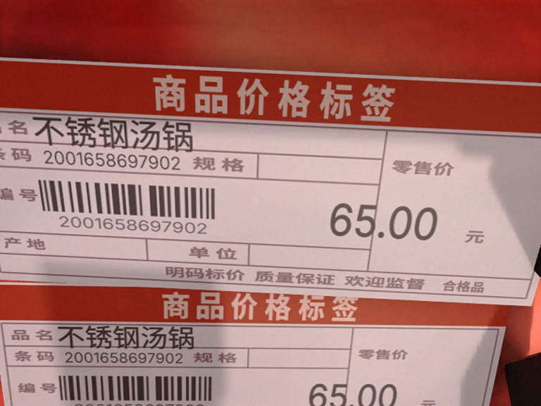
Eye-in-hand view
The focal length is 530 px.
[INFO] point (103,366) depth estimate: 97 millimetres
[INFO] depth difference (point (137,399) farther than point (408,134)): 21 millimetres
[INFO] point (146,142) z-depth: 80 millimetres
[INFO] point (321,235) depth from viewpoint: 86 millimetres
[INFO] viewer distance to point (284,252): 88 millimetres
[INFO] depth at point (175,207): 85 millimetres
